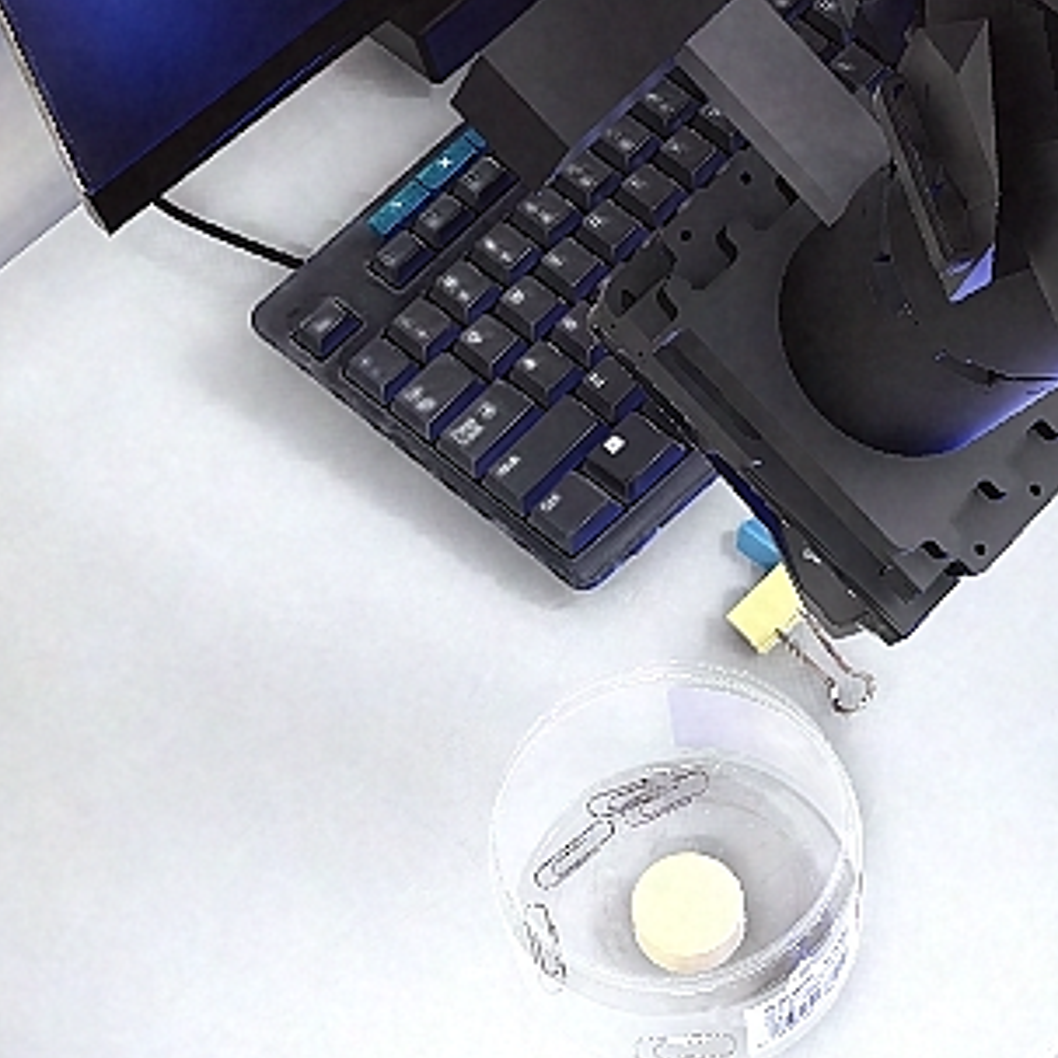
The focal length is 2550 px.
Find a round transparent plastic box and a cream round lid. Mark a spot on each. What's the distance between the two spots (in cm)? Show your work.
Round transparent plastic box: pixel (623, 728), depth ≈ 73.0 cm
Cream round lid: pixel (707, 923), depth ≈ 71.5 cm
Offset in the image plane ≈ 6.0 cm
Depth offset = 73.0 - 71.5 = 1.5 cm
Total distance = √(offset in the image plane² + depth offset²) = √(6.0² + 1.5²) = 6.2 cm
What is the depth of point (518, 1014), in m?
0.725
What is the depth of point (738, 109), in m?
0.511
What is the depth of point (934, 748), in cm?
75.4
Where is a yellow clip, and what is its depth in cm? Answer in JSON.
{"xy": [769, 609], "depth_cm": 76.4}
